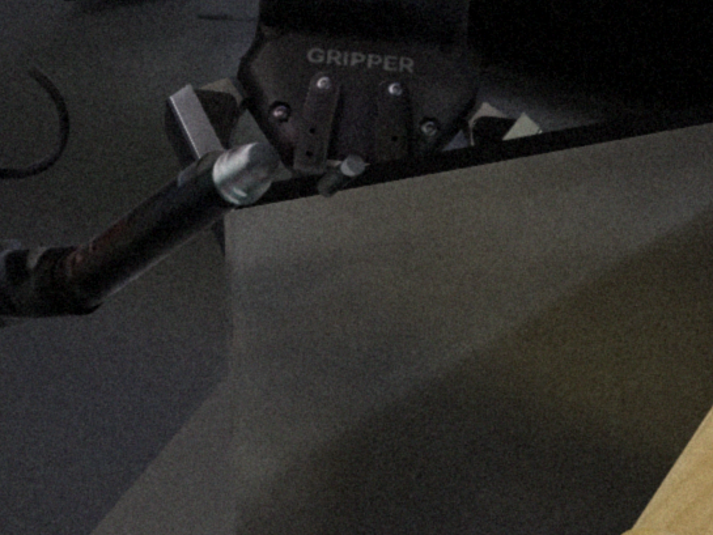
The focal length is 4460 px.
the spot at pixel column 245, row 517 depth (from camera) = 1.5 meters
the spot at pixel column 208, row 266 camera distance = 2.8 meters
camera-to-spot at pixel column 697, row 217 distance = 1.5 meters
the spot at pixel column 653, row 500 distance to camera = 1.3 meters
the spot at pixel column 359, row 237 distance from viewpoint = 1.4 meters
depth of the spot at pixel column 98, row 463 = 2.7 meters
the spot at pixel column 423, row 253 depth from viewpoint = 1.5 meters
